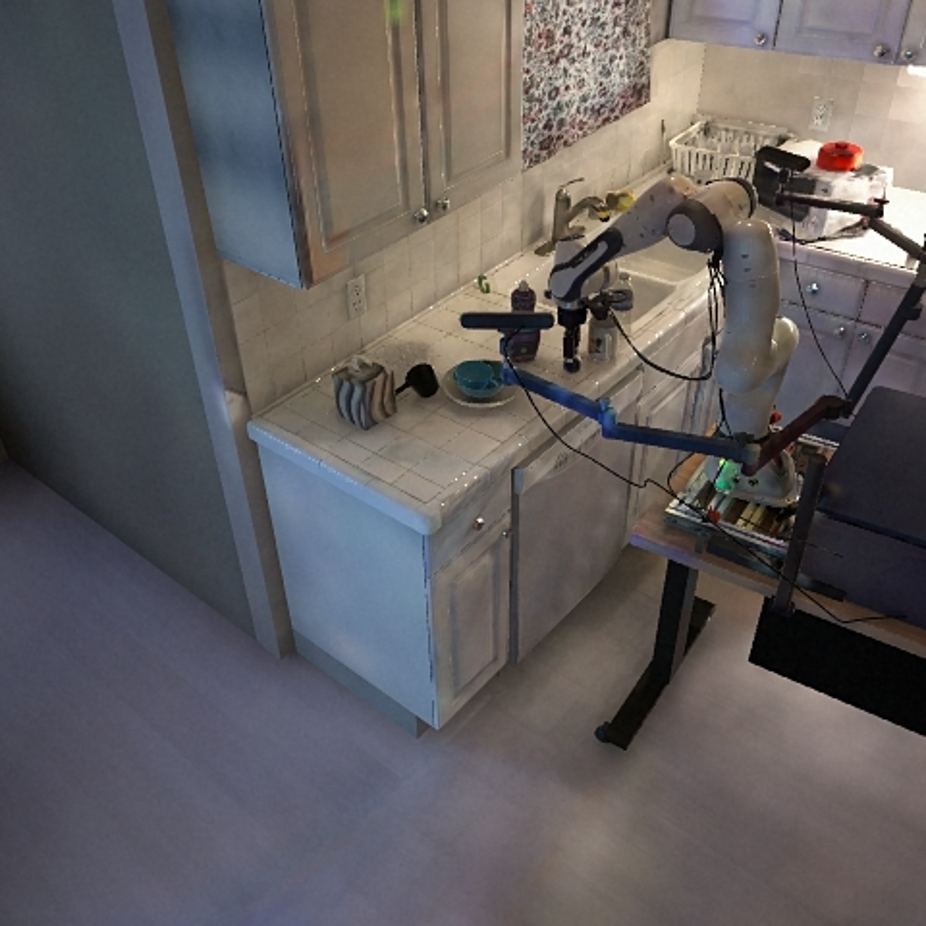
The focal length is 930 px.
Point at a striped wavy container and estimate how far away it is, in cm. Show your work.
Pixel: (354, 396)
Edges: (336, 400), (395, 392)
Size in the image = √((395 - 336)² + (400 - 392)²) = 60 px
True size ≈ 15.4 cm
Distance = focal length · true size / size in the image = 930 · 15.4 / 60 = 238.7 cm
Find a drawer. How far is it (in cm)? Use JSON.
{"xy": [473, 514], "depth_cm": 227.6}
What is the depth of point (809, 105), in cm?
337.2
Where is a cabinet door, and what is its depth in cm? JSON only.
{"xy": [357, 99], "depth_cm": 189.9}
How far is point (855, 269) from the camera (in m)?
2.910
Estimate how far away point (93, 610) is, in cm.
325.4
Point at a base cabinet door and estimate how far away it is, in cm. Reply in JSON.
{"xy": [462, 670], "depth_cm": 256.4}
